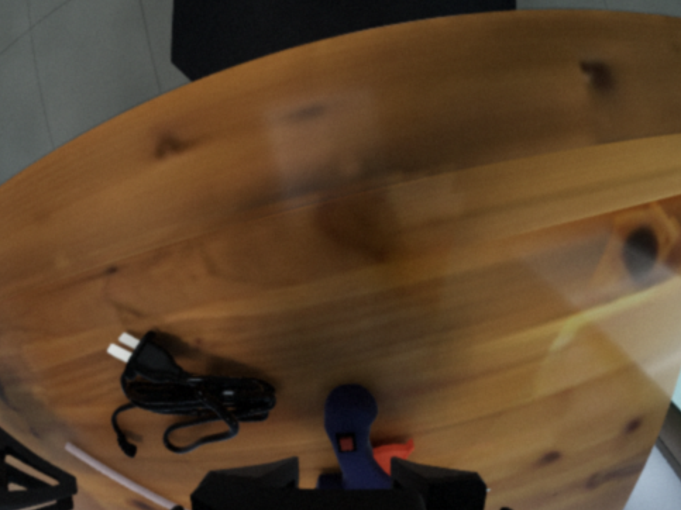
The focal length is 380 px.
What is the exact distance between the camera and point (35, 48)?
732 mm

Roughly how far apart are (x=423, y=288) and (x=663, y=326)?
0.594 ft

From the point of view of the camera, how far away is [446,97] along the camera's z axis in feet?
0.479

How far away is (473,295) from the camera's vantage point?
177mm

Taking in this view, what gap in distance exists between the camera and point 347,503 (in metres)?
0.093

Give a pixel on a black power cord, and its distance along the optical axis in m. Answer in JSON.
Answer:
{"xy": [241, 396], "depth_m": 0.175}

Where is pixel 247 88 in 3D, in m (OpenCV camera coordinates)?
(-0.040, -0.071, 0.146)

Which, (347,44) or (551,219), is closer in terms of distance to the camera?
(347,44)

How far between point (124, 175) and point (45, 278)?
0.093 meters

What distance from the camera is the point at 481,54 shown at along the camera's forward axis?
138 mm

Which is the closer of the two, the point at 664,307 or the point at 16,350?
the point at 664,307

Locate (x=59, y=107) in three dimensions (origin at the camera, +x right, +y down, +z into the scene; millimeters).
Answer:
(-797, -420, 800)

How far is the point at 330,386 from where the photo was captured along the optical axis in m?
0.197

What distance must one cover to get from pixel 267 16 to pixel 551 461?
695 millimetres

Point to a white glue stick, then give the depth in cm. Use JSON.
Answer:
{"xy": [141, 489], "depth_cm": 24.0}

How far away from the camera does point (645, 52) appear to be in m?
0.130

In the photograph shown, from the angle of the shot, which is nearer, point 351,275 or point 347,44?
point 347,44

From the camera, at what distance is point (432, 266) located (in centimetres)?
17.2

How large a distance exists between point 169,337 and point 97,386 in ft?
0.274
